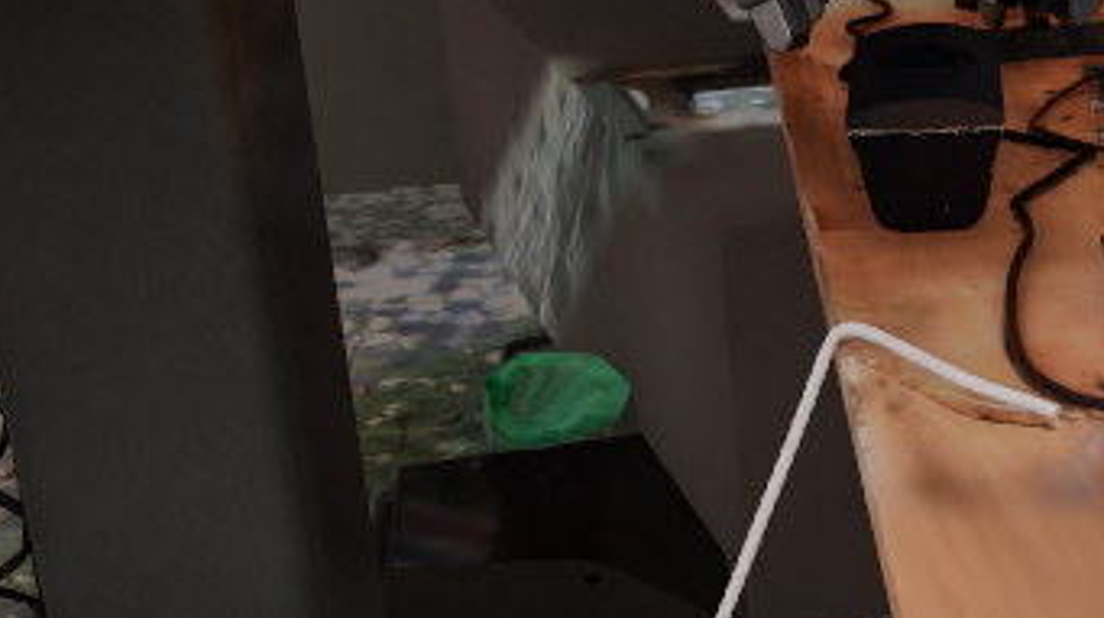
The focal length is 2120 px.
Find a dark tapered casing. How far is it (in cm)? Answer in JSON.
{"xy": [891, 173], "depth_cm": 94.2}
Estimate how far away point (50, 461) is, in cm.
102.4
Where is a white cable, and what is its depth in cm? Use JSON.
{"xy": [963, 376], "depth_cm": 78.7}
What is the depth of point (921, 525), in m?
0.702
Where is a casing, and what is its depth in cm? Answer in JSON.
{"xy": [921, 82], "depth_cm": 95.2}
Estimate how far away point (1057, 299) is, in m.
0.880
